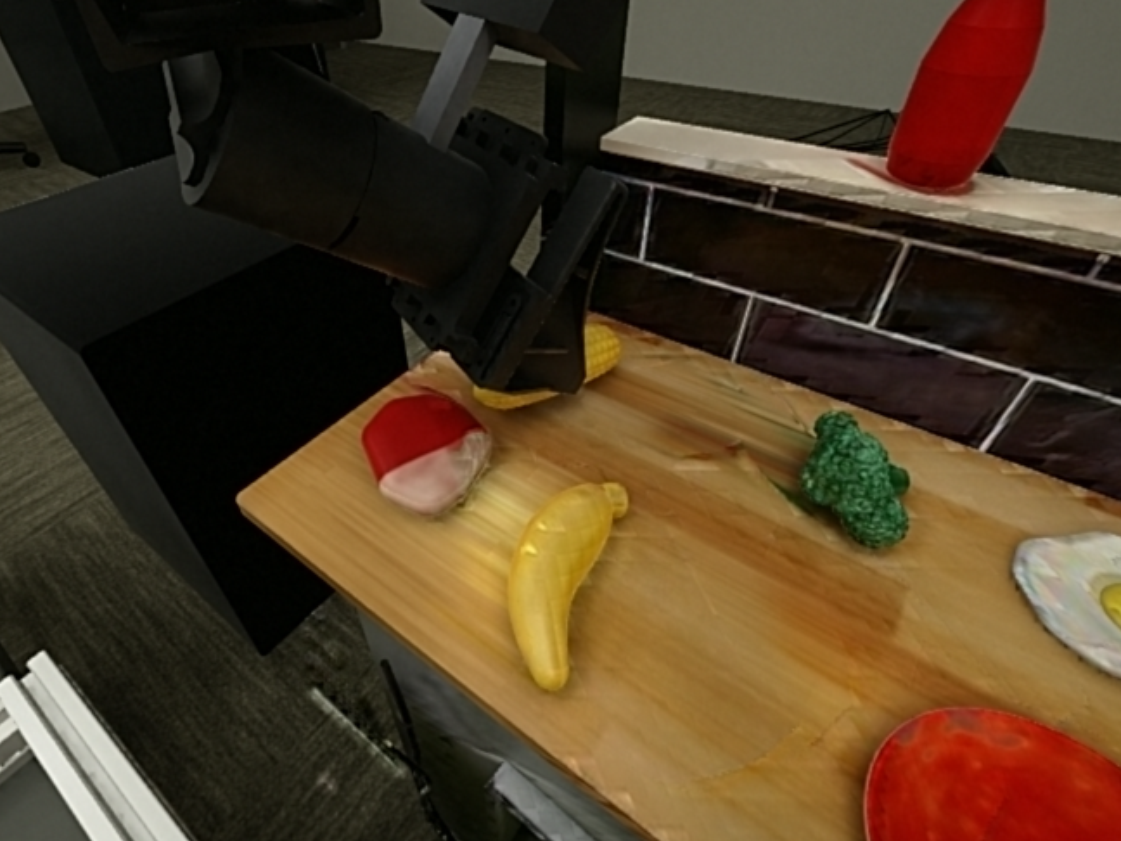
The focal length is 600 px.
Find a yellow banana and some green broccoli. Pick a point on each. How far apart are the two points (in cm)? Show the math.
Yellow banana: pixel (542, 603), depth ≈ 22.3 cm
Green broccoli: pixel (857, 487), depth ≈ 25.0 cm
Offset across the image ≈ 14.0 cm
Depth offset = 25.0 − 22.3 = 2.7 cm
Distance = √(offset across the image² + depth offset²) = √(14.0² + 2.7²) = 14.3 cm
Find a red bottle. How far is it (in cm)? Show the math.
Position in the image: (954, 128)
Edges: (944, 25), (1032, 69)
Size in pixels = √((1032 − 944)² + (69 − 25)²) = 98 px
True size ≈ 3.6 cm
Distance = focal length × true size / size in pixels = 600 × 3.6 / 98 = 22.0 cm
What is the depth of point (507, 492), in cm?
29.6
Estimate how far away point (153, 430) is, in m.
0.55
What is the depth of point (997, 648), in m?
0.23
